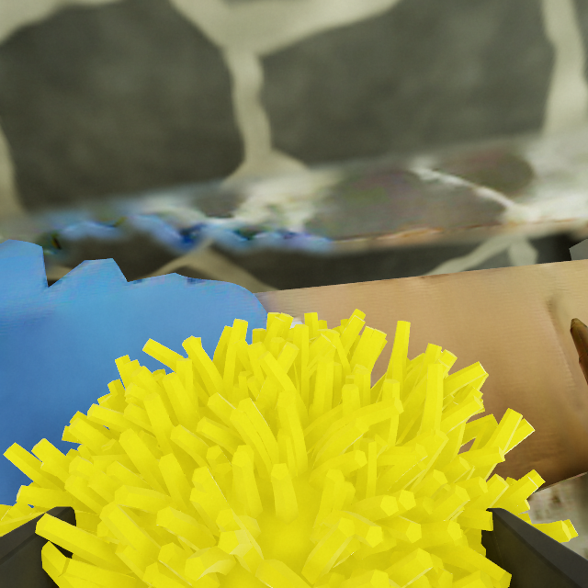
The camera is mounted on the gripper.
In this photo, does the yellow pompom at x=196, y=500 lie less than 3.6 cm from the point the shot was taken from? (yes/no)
no
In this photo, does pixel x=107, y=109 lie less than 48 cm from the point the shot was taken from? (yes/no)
yes
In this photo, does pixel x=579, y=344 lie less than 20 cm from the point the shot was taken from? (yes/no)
yes
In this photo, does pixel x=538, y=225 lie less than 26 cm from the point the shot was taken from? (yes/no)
no
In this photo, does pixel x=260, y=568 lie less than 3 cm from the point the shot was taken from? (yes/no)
no
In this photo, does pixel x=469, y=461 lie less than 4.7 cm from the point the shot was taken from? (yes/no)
no
